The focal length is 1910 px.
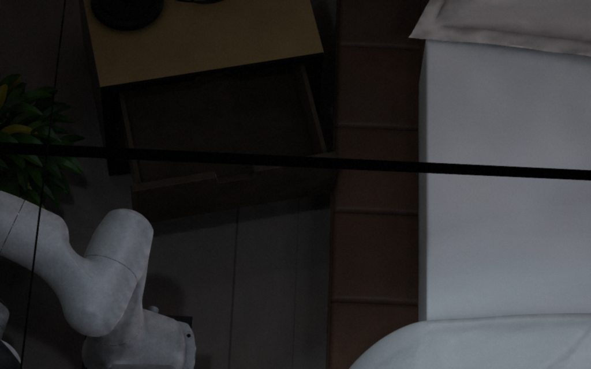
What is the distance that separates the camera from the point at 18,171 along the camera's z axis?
413.1 centimetres

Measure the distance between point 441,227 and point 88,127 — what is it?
1.017 m

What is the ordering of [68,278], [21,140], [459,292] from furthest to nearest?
[21,140]
[459,292]
[68,278]

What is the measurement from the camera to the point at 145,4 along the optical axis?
426.5 cm

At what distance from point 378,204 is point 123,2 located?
72.6 centimetres

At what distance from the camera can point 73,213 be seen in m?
4.436

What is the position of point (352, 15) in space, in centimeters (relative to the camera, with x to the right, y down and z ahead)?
(13.3, -39.5, 447.0)

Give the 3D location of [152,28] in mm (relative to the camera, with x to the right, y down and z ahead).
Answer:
(-318, -347, 4248)

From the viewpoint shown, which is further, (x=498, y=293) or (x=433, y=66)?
(x=433, y=66)

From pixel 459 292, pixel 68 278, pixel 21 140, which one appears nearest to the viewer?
pixel 68 278

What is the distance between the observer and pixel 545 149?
4.081m

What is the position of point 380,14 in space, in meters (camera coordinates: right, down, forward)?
(0.199, -0.398, 4.470)

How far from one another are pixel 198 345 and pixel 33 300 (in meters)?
0.392

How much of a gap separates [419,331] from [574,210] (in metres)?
0.453

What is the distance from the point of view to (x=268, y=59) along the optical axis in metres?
4.215

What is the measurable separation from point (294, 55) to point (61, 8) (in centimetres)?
78.7

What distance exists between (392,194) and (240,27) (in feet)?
1.646

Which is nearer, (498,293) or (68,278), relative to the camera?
(68,278)

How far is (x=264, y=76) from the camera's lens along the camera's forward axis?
438.7 cm

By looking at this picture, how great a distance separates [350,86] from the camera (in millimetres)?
4366

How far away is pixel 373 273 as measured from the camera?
161.91 inches

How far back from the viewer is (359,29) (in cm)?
445.1

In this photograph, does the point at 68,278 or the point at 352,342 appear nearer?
the point at 68,278
